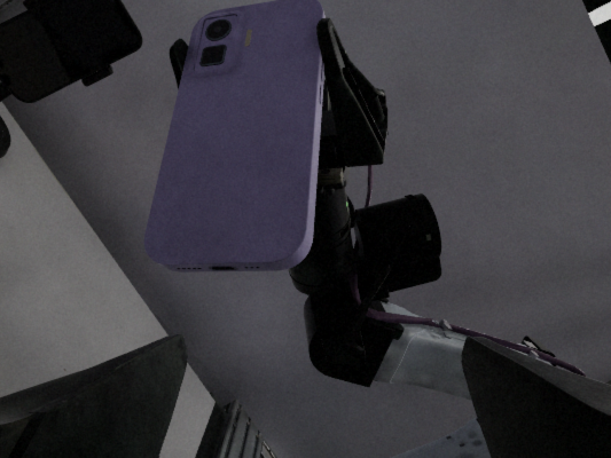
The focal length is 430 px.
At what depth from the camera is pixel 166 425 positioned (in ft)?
0.41

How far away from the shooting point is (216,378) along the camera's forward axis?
2.466 ft

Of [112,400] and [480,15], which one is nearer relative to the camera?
[112,400]

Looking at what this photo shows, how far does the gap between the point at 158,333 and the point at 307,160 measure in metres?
0.56

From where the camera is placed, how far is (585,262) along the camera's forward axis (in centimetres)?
71.5

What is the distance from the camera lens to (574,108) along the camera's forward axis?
674 millimetres

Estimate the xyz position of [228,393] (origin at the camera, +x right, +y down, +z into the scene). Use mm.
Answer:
(-133, 287, 756)

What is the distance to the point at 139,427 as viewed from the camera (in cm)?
10.9

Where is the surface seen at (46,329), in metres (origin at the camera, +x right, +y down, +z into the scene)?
(-0.274, 0.106, 0.466)

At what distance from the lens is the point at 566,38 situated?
65.7cm

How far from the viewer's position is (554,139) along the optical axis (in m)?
0.68

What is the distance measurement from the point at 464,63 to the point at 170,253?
0.63 meters

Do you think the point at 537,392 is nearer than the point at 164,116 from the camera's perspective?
Yes

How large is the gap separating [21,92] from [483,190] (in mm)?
642

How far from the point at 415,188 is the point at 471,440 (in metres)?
0.39

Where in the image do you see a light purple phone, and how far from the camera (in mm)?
(232, 95), 216 mm

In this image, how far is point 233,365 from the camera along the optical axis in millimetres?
748

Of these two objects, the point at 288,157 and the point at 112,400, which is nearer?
the point at 112,400
